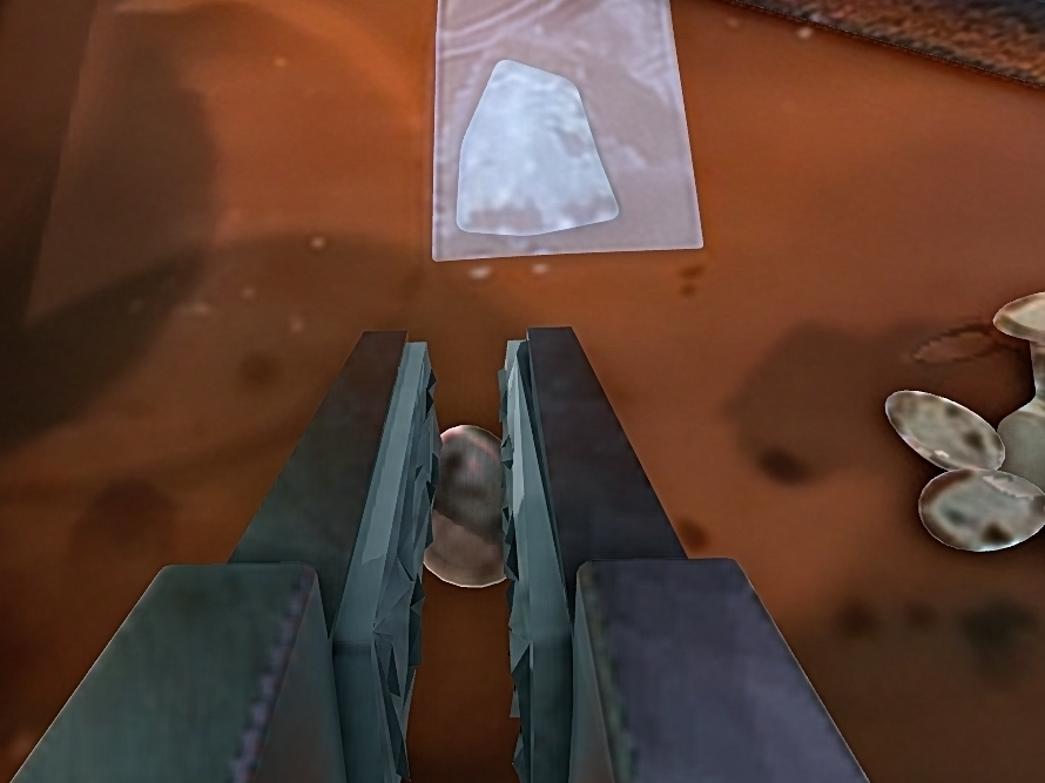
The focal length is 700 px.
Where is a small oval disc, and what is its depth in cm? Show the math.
Pixel: (973, 495)
Endpoints: (984, 468), (984, 550)
Span in pixels = 550 - 468 = 82 px
True span ≈ 1.2 cm
Depth = focal length · true span / span in pixels = 700 · 1.2 / 82 = 10.2 cm
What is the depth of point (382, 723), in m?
0.037
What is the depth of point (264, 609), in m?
0.029
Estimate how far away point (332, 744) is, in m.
0.034
